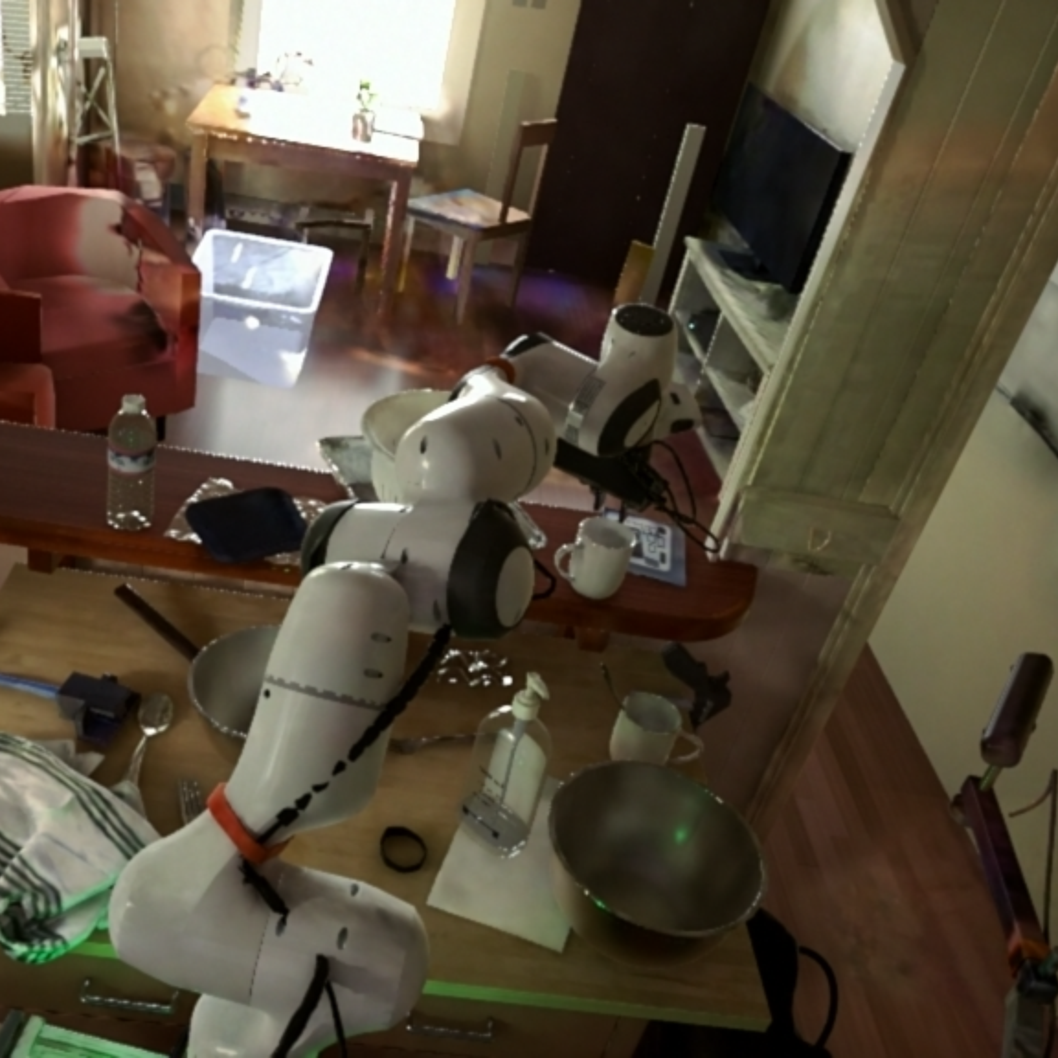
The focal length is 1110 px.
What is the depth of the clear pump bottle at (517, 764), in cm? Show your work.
True size ≈ 9.6 cm
Edge pixels: (472, 752), (547, 773)
Size in pixels = √((547 - 472)² + (773 - 752)²) = 78 px
Distance = focal length · true size / size in pixels = 1110 · 9.6 / 78 = 136.6 cm
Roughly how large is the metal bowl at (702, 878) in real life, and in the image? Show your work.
True size ≈ 25.0 cm
Edge pixels: (565, 779), (725, 939)
Size in pixels = √((725 - 565)² + (939 - 779)²) = 226 px
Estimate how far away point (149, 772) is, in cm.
141.3
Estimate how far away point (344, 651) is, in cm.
85.2
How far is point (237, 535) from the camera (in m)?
1.564
